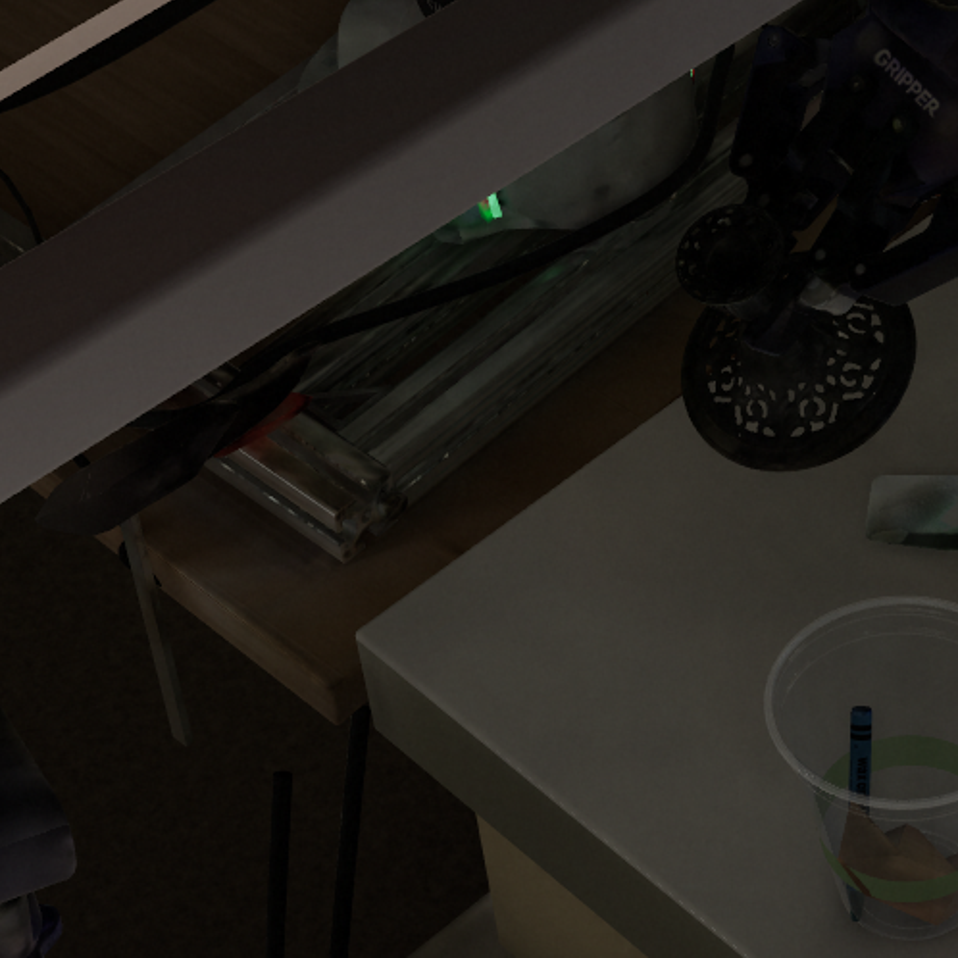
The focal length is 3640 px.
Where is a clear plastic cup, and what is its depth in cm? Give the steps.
Pixel: (928, 668)
Edges: (838, 888), (939, 598)
Size in the image = sqrt((939 - 838)^2 + (888 - 598)^2) = 307 px
True size ≈ 11.3 cm
Depth = focal length * true size / size in the image = 3640 * 11.3 / 307 = 134.0 cm
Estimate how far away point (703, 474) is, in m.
1.504
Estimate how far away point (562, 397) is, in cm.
185.5
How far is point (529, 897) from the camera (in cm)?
153.5
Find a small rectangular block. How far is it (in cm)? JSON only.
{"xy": [937, 499], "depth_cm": 148.7}
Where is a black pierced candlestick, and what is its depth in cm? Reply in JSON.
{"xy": [751, 291], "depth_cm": 133.3}
